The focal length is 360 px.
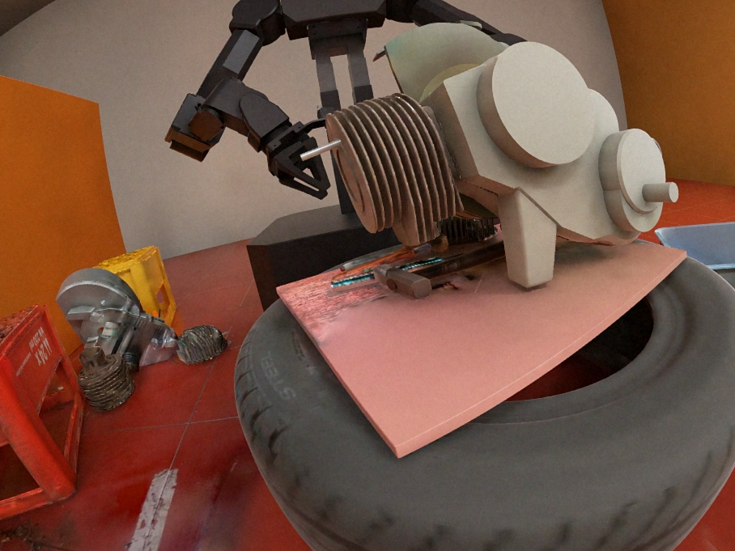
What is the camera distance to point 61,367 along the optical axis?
0.617m

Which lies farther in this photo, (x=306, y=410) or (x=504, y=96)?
(x=504, y=96)

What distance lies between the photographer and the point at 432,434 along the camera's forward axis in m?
0.176

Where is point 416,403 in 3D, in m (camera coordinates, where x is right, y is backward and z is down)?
(0.029, -0.200, 0.076)

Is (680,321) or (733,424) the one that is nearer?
(733,424)

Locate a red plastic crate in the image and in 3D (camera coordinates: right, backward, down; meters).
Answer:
(9, 389), at (-0.509, -0.301, 0.164)

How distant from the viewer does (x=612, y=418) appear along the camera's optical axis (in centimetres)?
15.8

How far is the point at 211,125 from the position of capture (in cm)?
52.2

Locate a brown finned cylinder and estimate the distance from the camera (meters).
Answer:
(97,382), 0.584 meters

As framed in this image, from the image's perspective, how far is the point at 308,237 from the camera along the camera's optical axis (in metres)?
0.725

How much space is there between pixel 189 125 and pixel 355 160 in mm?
482

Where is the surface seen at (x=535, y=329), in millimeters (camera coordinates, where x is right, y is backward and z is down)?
(129, -250, 42)

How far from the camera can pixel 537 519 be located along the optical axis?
12.3cm

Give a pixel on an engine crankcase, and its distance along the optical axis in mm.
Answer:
(455, 117), 276 mm

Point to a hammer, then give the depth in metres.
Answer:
(418, 279), 0.342 metres

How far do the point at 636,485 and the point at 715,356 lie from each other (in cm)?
13.4

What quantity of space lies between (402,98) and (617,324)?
53.2 cm

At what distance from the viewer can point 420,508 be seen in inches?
5.72

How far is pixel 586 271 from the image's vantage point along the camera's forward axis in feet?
1.095

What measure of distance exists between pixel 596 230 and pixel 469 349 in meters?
0.203

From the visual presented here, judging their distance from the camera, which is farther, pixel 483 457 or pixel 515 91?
pixel 515 91
